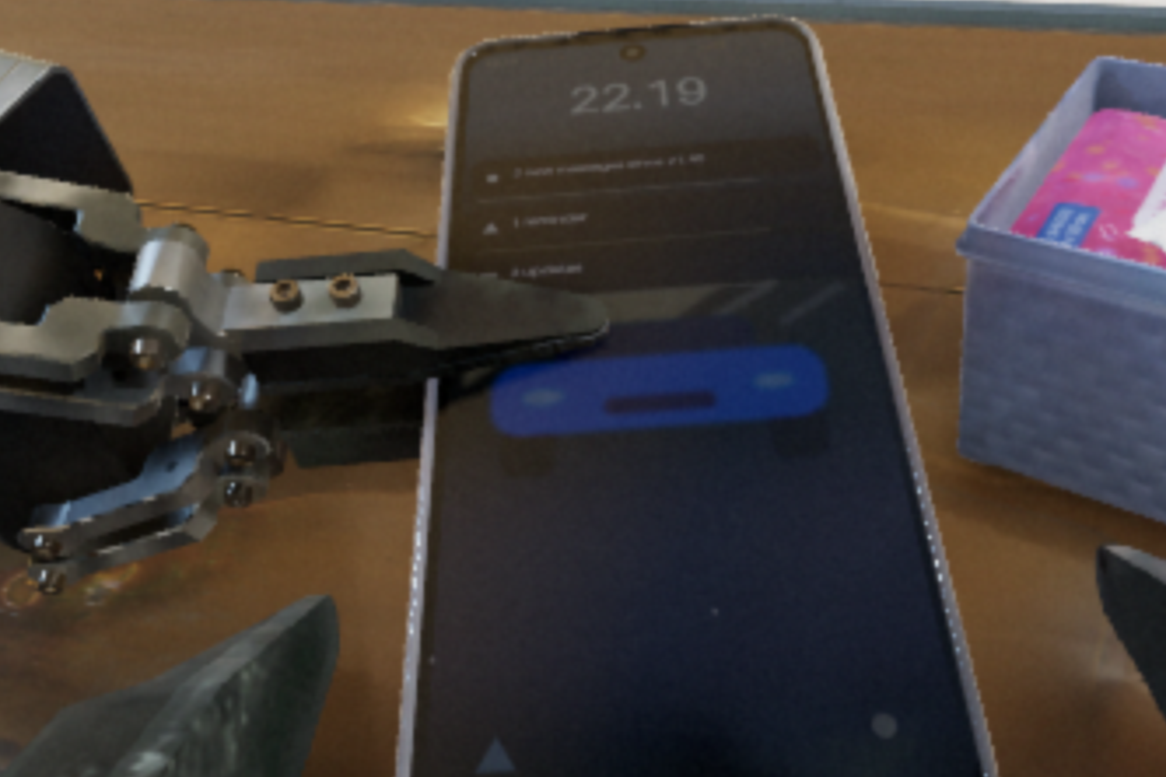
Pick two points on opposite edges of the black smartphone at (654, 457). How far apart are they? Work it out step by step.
Physical span ≈ 8.0 cm
Opposite edges: (420, 472), (916, 441)
Span in pixels = sqrt((916 - 420)^2 + (472 - 441)^2) = 497 px
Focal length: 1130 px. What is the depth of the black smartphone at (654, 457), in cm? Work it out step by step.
Distance = focal length * physical span / span in pixels = 1130 * 8.0 / 497 = 18.2 cm
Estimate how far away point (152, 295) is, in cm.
18.1
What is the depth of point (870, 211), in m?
0.495
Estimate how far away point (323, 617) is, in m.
0.126
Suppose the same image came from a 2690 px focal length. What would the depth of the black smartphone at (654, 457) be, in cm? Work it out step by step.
Distance = focal length * physical span / span in pixels = 2690 * 8.0 / 497 = 43.3 cm
